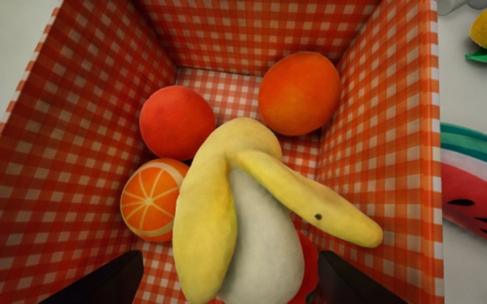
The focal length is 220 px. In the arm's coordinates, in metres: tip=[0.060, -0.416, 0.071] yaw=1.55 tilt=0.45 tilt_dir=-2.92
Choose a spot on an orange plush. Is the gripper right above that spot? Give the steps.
Orange plush: at (310, 77)
Where the gripper would land: (243, 243)
Gap right in the picture: about 0.042 m
Gap up in the picture: about 0.096 m
Picture right, in the arm's axes = (cos(yaw), sin(yaw)) = (cos(1.55), sin(1.55)) = (0.021, 1.000)
Picture up, in the arm's axes = (-sin(yaw), cos(yaw)) = (-1.000, 0.021)
Move = gap right * picture right + gap up * picture up = 0.042 * (0.021, 1.000) + 0.096 * (-1.000, 0.021) = (-0.095, 0.044) m
New position = tip + move = (0.060, -0.416) + (-0.095, 0.044) = (-0.035, -0.372) m
Length of the move = sqrt((-0.095)^2 + 0.044^2) = 0.105 m
Lined up (within 0.02 m)? 0.105 >= 0.02, so no
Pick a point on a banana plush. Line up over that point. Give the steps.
Banana plush: at (218, 192)
Where the gripper would land: (243, 243)
Gap right in the picture: about -0.005 m
Gap up in the picture: about 0.026 m
Picture right, in the arm's axes = (cos(yaw), sin(yaw)) = (cos(1.55), sin(1.55)) = (0.021, 1.000)
Picture up, in the arm's axes = (-sin(yaw), cos(yaw)) = (-1.000, 0.021)
Move = gap right * picture right + gap up * picture up = -0.005 * (0.021, 1.000) + 0.026 * (-1.000, 0.021) = (-0.026, -0.004) m
New position = tip + move = (0.060, -0.416) + (-0.026, -0.004) = (0.034, -0.420) m
Length of the move = sqrt((-0.026)^2 + (-0.004)^2) = 0.026 m
Lined up to begin with (within 0.02 m)? 0.026 >= 0.02, so no
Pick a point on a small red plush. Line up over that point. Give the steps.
Small red plush: at (176, 130)
Where the gripper would land: (243, 243)
Gap right in the picture: about -0.041 m
Gap up in the picture: about 0.066 m
Picture right, in the arm's axes = (cos(yaw), sin(yaw)) = (cos(1.55), sin(1.55)) = (0.021, 1.000)
Picture up, in the arm's axes = (-sin(yaw), cos(yaw)) = (-1.000, 0.021)
Move = gap right * picture right + gap up * picture up = -0.041 * (0.021, 1.000) + 0.066 * (-1.000, 0.021) = (-0.067, -0.040) m
New position = tip + move = (0.060, -0.416) + (-0.067, -0.040) = (-0.007, -0.456) m
Length of the move = sqrt((-0.067)^2 + (-0.040)^2) = 0.078 m
Lined up to begin with (within 0.02 m)? 0.078 >= 0.02, so no
